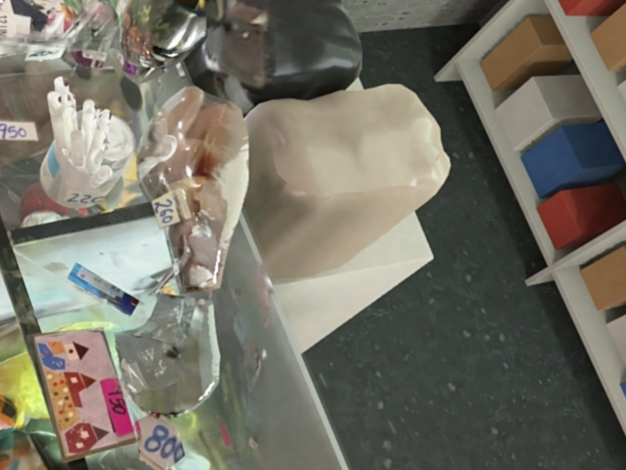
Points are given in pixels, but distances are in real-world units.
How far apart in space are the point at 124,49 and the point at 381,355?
66.67 inches

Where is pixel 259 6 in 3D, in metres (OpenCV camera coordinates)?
(-0.072, -0.308, 1.209)

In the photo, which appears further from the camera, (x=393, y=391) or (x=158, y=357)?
(x=393, y=391)

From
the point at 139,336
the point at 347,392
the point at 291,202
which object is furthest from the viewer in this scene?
the point at 347,392

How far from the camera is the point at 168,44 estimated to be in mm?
1033

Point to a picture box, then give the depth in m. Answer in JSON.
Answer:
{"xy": [90, 412], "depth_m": 0.842}

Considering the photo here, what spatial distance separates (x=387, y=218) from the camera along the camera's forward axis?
1.28m

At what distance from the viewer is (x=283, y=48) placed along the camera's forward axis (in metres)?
1.20

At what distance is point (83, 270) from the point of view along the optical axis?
2.966ft

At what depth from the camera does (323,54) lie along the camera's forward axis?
4.029 ft

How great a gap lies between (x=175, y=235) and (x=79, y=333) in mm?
158

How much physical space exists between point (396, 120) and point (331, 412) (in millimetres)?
1351

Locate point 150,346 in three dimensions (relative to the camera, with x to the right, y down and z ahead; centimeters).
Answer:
(-16.6, 11.3, 89.6)

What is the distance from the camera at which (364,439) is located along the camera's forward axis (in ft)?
8.01

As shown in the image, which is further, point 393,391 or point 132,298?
point 393,391

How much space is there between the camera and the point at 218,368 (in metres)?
0.93

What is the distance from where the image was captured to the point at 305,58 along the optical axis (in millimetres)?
1216

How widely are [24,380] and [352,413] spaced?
1.49 metres
